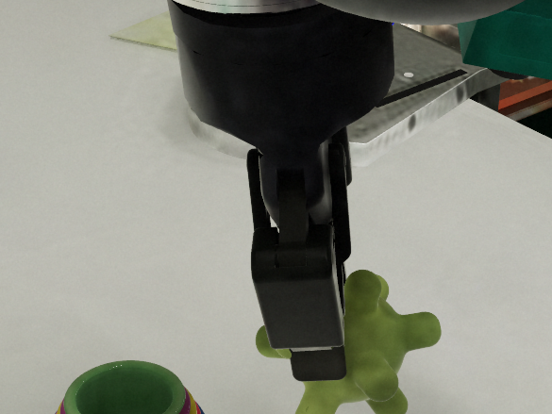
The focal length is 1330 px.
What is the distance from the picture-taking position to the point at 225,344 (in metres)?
0.77

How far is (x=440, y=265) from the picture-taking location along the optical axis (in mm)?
839

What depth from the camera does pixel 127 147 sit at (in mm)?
975

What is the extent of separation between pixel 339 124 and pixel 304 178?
0.02 m

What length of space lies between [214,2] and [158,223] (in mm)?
490

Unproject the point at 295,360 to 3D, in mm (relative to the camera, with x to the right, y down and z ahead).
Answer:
(8, 60, 521)

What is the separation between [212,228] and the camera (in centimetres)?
87.8

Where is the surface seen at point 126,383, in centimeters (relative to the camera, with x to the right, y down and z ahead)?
(-7.1, 8.4, 63.0)

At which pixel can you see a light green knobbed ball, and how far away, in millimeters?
[372,320], 530 millimeters

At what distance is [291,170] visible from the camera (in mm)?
449

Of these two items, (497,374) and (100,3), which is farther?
(100,3)

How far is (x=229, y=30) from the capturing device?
41.6 centimetres

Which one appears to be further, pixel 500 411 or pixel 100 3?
pixel 100 3

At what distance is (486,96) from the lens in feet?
3.51

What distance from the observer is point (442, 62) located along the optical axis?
1.05 metres

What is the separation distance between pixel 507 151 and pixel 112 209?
290 millimetres

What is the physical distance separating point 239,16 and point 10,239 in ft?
1.58

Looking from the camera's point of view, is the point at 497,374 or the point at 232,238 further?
the point at 232,238
